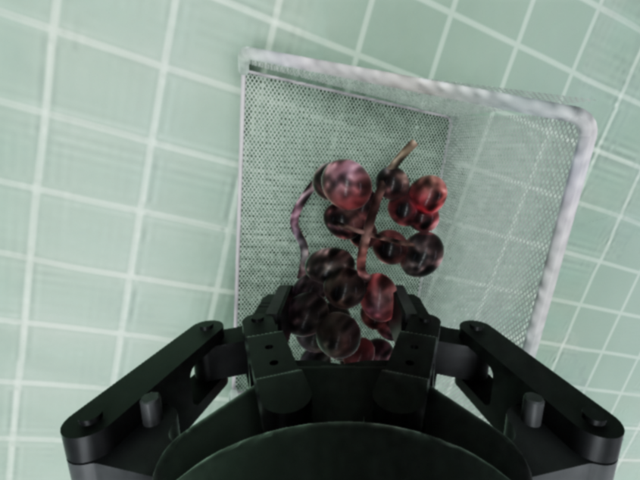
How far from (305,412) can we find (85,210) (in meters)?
0.17

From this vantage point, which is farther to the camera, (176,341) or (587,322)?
(587,322)

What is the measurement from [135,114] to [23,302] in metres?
0.12

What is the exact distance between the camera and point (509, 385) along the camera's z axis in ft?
0.33

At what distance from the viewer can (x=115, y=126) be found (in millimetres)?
183

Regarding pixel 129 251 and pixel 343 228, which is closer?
pixel 343 228

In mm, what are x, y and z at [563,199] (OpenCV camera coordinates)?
(87, -14, 117)

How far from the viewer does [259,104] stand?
0.19m

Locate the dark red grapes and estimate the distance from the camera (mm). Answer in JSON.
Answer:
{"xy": [329, 328], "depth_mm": 158}

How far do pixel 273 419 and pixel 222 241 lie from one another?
0.14m

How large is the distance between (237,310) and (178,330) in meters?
0.04

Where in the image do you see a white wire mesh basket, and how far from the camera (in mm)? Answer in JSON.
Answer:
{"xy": [499, 101], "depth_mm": 119}

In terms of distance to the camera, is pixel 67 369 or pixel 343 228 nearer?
pixel 343 228

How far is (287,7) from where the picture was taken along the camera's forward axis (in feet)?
0.60

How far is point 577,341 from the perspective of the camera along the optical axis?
0.28 meters

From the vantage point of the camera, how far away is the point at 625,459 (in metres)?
0.34

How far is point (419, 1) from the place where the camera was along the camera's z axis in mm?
192

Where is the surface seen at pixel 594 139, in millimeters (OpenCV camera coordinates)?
(92, -34, 109)

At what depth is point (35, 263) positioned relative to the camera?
194 millimetres
